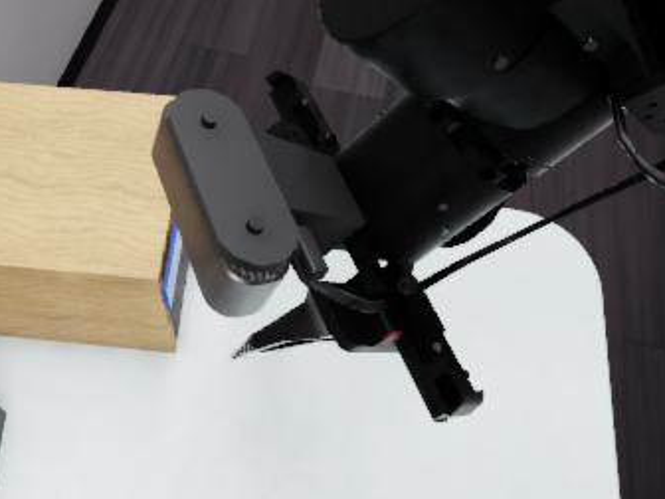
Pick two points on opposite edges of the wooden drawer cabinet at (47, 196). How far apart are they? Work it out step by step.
Real span ~ 16.5 cm
Opposite edges: (33, 338), (58, 87)
Span in the image = sqrt((58 - 33)**2 + (338 - 87)**2) = 252 px
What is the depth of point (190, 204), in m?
0.233
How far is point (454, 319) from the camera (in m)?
0.476
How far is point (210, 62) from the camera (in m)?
1.490
